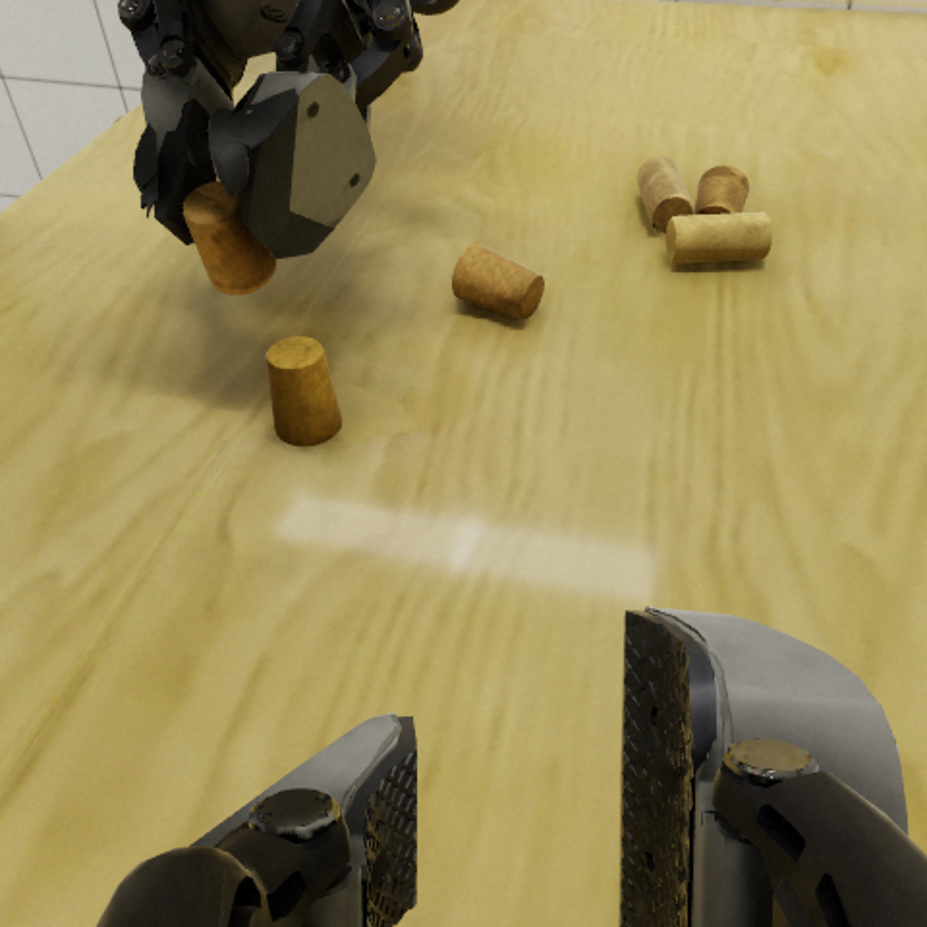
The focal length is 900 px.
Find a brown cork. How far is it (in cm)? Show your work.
Location: (308, 408)
Edges: (295, 336), (311, 445)
Apparent span = sqrt((311 - 295)^2 + (445 - 336)^2) = 110 px
Actual span: about 3.6 cm
Depth = focal length * actual span / apparent span = 900 * 3.6 / 110 = 29.5 cm
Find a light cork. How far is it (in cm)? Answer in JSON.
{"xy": [663, 182], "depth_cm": 39.0}
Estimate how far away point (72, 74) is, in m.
0.802
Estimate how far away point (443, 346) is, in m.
0.334
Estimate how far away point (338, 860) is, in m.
0.078
